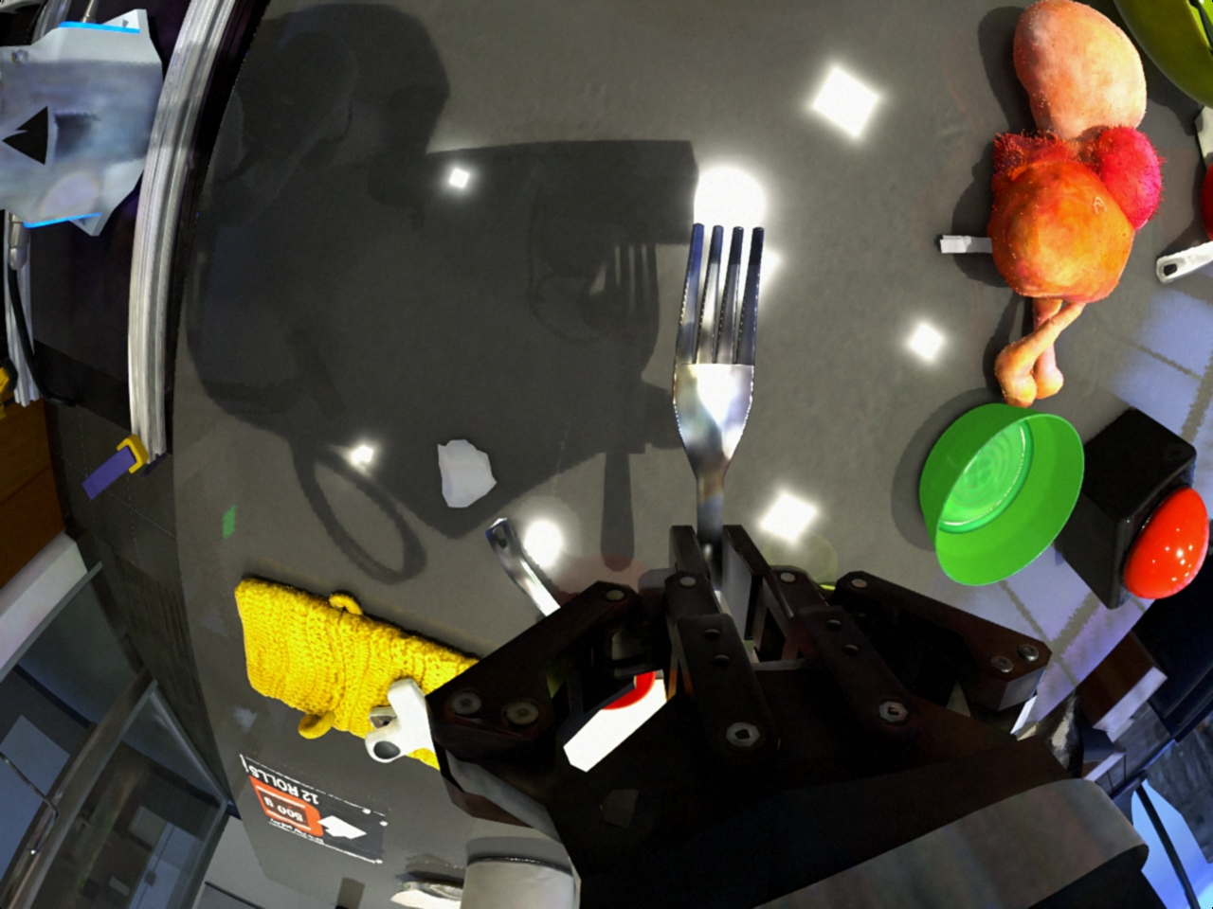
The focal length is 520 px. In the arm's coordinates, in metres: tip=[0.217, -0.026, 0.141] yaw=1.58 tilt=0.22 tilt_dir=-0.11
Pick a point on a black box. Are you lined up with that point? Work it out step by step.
Black box: at (1127, 490)
Going straight down, the gripper lands at: (673, 415)
Offset right in the picture ≈ 0.310 m
Offset up in the picture ≈ -0.017 m
Picture right, in the arm's axes = (cos(yaw), sin(yaw)) = (cos(1.58), sin(1.58)) = (-0.009, 1.000)
Picture up, in the arm's axes = (-sin(yaw), cos(yaw)) = (-1.000, -0.009)
Move = offset right × picture right + offset up × picture up = 0.310 × (-0.009, 1.000) + (-0.017) × (-1.000, -0.009) = (0.014, 0.310) m
New position = tip + move = (0.217, -0.026) + (0.014, 0.310) = (0.231, 0.284) m
Distance to move = √(0.014² + 0.310²) = 0.310 m
Lined up (within 0.02 m)? 0.310 ≥ 0.02, so no
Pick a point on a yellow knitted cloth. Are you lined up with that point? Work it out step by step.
Yellow knitted cloth: at (323, 651)
Going straight down, the gripper lands at: (673, 415)
Offset right in the picture ≈ -0.255 m
Offset up in the picture ≈ -0.187 m
Picture right, in the arm's axes = (cos(yaw), sin(yaw)) = (cos(1.58), sin(1.58)) = (-0.009, 1.000)
Picture up, in the arm's axes = (-sin(yaw), cos(yaw)) = (-1.000, -0.009)
Move = offset right × picture right + offset up × picture up = -0.255 × (-0.009, 1.000) + (-0.187) × (-1.000, -0.009) = (0.189, -0.253) m
New position = tip + move = (0.217, -0.026) + (0.189, -0.253) = (0.406, -0.279) m
Distance to move = √(0.189² + (-0.253)²) = 0.316 m
Lined up (within 0.02 m)? 0.316 ≥ 0.02, so no
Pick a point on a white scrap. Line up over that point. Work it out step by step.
White scrap: at (466, 478)
Going straight down, the gripper lands at: (673, 415)
Offset right in the picture ≈ -0.115 m
Offset up in the picture ≈ -0.039 m
Picture right, in the arm's axes = (cos(yaw), sin(yaw)) = (cos(1.58), sin(1.58)) = (-0.009, 1.000)
Picture up, in the arm's axes = (-sin(yaw), cos(yaw)) = (-1.000, -0.009)
Move = offset right × picture right + offset up × picture up = -0.115 × (-0.009, 1.000) + (-0.039) × (-1.000, -0.009) = (0.040, -0.115) m
New position = tip + move = (0.217, -0.026) + (0.040, -0.115) = (0.257, -0.141) m
Distance to move = √(0.040² + (-0.115)²) = 0.122 m
Lined up before the move (within 0.02 m)? 0.122 ≥ 0.02, so no
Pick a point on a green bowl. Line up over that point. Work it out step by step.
Green bowl: at (1025, 470)
Going straight down, the gripper lands at: (673, 415)
Offset right in the picture ≈ 0.252 m
Offset up in the picture ≈ -0.030 m
Picture right, in the arm's axes = (cos(yaw), sin(yaw)) = (cos(1.58), sin(1.58)) = (-0.009, 1.000)
Picture up, in the arm's axes = (-sin(yaw), cos(yaw)) = (-1.000, -0.009)
Move = offset right × picture right + offset up × picture up = 0.252 × (-0.009, 1.000) + (-0.030) × (-1.000, -0.009) = (0.028, 0.252) m
New position = tip + move = (0.217, -0.026) + (0.028, 0.252) = (0.245, 0.226) m
Distance to move = √(0.028² + 0.252²) = 0.254 m
Lined up before the move (within 0.02 m)? 0.254 ≥ 0.02, so no
